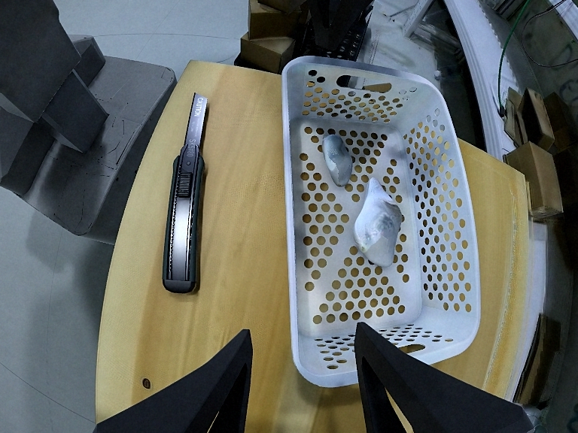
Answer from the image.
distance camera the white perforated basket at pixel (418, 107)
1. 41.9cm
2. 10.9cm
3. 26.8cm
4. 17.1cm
3
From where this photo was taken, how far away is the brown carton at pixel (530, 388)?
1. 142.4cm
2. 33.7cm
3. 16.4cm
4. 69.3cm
2
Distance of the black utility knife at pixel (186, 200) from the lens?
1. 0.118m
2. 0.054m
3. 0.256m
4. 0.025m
3
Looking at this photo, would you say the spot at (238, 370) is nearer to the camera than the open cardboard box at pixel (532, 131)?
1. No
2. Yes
2
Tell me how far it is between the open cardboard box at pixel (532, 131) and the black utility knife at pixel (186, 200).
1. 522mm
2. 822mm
2
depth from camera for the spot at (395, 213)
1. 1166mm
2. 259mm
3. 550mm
2
